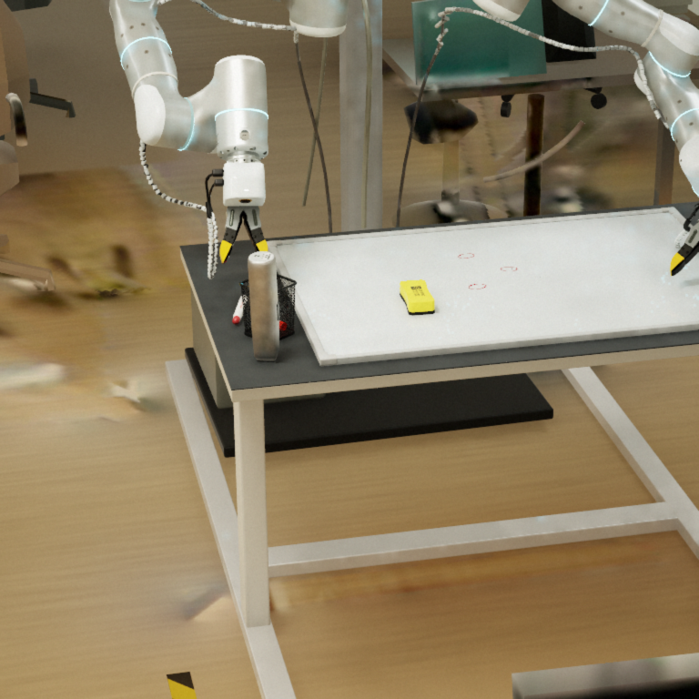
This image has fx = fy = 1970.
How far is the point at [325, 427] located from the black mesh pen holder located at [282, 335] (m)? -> 1.18 m
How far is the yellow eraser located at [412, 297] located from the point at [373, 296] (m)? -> 0.10 m
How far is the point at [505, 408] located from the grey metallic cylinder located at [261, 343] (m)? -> 1.48 m
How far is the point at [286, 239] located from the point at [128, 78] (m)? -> 0.50 m
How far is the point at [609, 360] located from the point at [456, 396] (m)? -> 1.39 m
